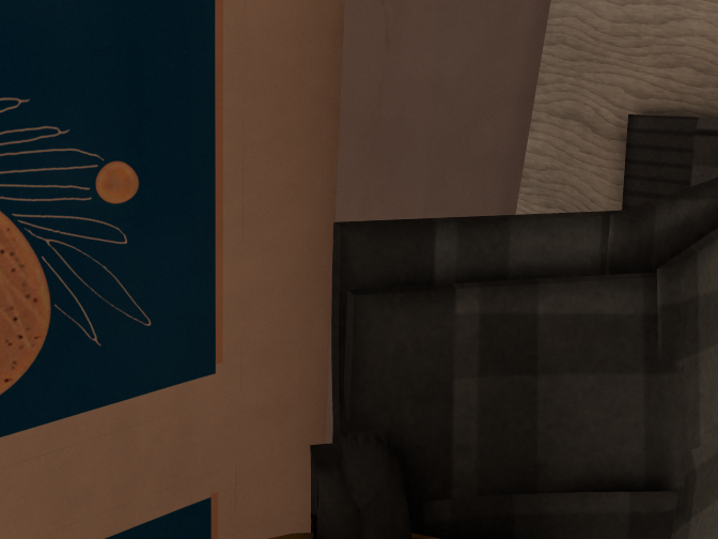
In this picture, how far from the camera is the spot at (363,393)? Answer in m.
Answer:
Maybe 0.171 metres.
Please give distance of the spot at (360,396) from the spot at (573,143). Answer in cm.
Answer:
roughly 25.1 centimetres
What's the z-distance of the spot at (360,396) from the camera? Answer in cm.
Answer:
I'd say 17.1 centimetres.
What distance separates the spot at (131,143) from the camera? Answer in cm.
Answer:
About 56.8 centimetres from the camera.
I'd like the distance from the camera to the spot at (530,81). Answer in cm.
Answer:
The spot at (530,81) sits about 51.2 centimetres away.
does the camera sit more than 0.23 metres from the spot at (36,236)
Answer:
Yep
